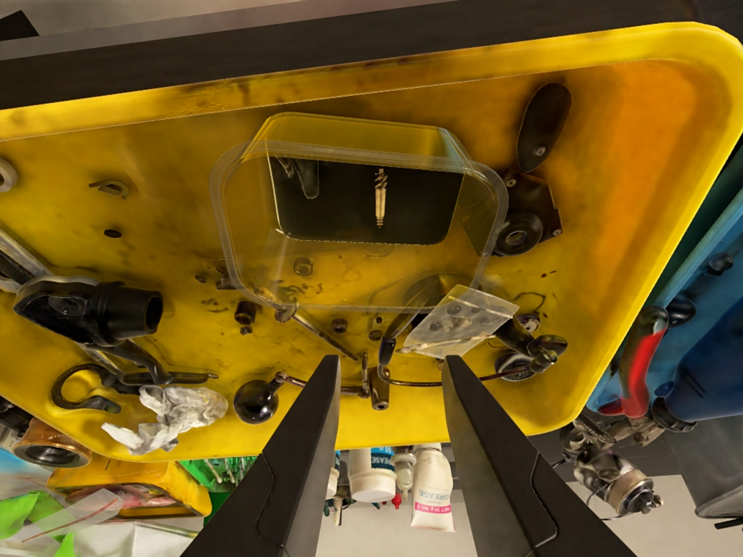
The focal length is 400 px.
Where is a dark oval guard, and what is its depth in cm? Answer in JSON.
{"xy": [548, 106], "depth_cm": 15.7}
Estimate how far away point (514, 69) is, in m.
0.116
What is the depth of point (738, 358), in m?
0.217
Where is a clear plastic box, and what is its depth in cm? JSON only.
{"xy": [315, 245], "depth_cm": 20.7}
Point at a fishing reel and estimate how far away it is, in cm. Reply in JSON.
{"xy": [622, 482], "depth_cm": 33.7}
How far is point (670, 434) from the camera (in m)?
0.386
